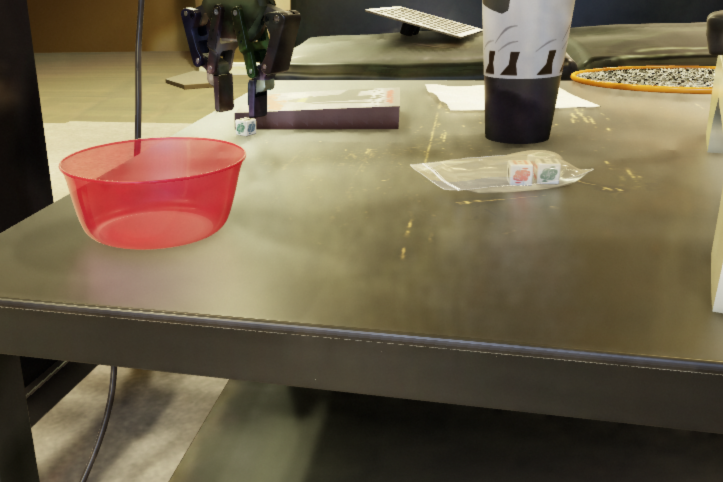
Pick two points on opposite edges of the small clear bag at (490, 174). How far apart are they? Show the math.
Actual size: about 10.4 cm
Edge pixels: (430, 180), (574, 166)
Size in pixels = sqrt((574 - 430)^2 + (180 - 166)^2) = 145 px
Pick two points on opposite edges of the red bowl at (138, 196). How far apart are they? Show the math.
Actual size: about 10.0 cm
Edge pixels: (72, 199), (235, 187)
Size in pixels = sqrt((235 - 72)^2 + (199 - 187)^2) = 163 px
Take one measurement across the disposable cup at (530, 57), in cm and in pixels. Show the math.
Actual size: about 7.0 cm
Edge pixels: (483, 57), (564, 57)
Size in pixels = 564 - 483 = 81 px
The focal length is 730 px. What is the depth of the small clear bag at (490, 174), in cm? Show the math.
Distance = focal length * actual size / size in pixels = 730 * 10.4 / 145 = 52.4 cm
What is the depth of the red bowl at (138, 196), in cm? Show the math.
Distance = focal length * actual size / size in pixels = 730 * 10.0 / 163 = 44.8 cm
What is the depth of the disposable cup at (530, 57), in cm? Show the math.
Distance = focal length * actual size / size in pixels = 730 * 7.0 / 81 = 63.1 cm
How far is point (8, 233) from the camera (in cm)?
48.7
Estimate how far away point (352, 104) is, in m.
0.768
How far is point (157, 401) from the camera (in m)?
1.009
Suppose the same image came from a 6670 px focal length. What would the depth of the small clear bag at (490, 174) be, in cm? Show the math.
Distance = focal length * actual size / size in pixels = 6670 * 10.4 / 145 = 478.4 cm
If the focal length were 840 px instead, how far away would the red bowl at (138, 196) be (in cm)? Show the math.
Distance = focal length * actual size / size in pixels = 840 * 10.0 / 163 = 51.5 cm
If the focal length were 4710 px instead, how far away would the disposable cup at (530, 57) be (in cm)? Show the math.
Distance = focal length * actual size / size in pixels = 4710 * 7.0 / 81 = 407.0 cm
